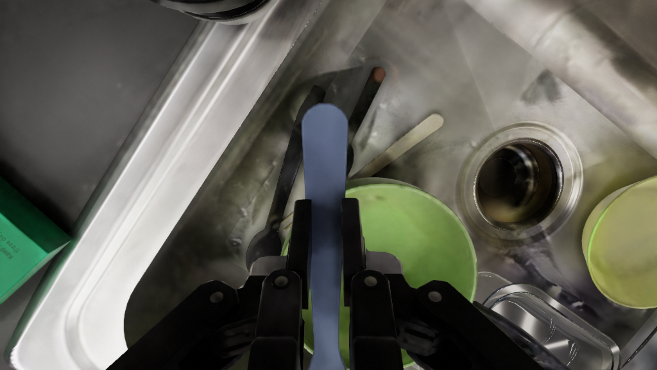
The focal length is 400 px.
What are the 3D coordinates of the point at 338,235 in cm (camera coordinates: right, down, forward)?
(0.4, 2.0, 16.1)

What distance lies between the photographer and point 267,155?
337 mm

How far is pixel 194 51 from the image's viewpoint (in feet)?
0.642

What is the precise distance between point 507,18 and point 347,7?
135mm

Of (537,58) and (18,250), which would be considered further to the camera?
(537,58)

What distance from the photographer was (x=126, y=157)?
20.3 centimetres

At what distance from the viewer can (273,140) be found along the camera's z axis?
1.096 feet

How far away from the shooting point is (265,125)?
0.323 metres

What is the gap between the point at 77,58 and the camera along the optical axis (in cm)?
19.6

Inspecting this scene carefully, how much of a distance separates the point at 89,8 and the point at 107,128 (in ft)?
0.187

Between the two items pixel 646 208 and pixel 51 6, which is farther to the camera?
pixel 646 208

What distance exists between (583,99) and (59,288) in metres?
0.416

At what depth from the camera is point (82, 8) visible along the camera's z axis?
0.191 meters

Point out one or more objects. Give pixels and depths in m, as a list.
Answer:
- blue fork (328, 188): 0.156 m

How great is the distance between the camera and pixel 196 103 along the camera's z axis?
20.1cm

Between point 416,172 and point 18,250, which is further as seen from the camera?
point 416,172

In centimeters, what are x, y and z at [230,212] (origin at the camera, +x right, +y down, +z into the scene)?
(-8.4, 2.4, 34.4)

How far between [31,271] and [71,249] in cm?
1.9
